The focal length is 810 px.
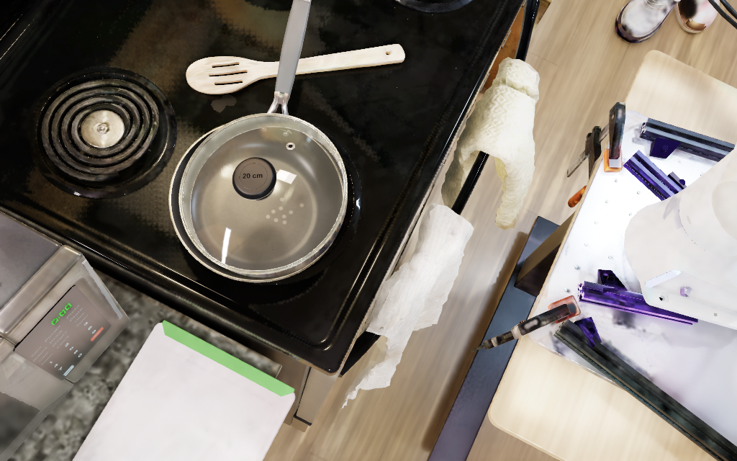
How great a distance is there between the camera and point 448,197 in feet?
4.736

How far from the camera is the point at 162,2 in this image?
111.9 cm

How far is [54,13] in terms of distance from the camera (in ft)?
3.590

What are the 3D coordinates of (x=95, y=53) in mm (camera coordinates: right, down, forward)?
(-366, -237, 1082)

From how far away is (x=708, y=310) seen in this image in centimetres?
115.1

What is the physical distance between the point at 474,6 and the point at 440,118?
19.2cm

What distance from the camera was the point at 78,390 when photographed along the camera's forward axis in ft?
3.254

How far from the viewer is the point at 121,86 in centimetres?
105.9

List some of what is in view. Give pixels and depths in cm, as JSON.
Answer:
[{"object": "wooden spatula", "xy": [199, 68], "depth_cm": 108.2}, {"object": "pan", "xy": [287, 65], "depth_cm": 101.2}, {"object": "lace-up shoe", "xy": [633, 24], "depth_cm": 224.3}, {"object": "cream towel", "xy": [504, 108], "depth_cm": 119.3}, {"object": "white towel", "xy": [397, 298], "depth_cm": 107.7}, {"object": "stove burner coil", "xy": [110, 129], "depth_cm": 103.5}]

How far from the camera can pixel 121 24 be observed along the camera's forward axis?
1100 millimetres

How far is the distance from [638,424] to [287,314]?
533 millimetres

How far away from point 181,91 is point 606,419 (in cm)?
74.4

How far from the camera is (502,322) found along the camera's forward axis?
74.07 inches

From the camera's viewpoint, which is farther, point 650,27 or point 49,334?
point 650,27

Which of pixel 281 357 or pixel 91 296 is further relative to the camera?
pixel 281 357

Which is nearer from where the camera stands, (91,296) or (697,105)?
(91,296)

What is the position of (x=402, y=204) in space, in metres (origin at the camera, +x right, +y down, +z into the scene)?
(0.045, -0.033, 1.056)

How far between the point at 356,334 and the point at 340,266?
0.091m
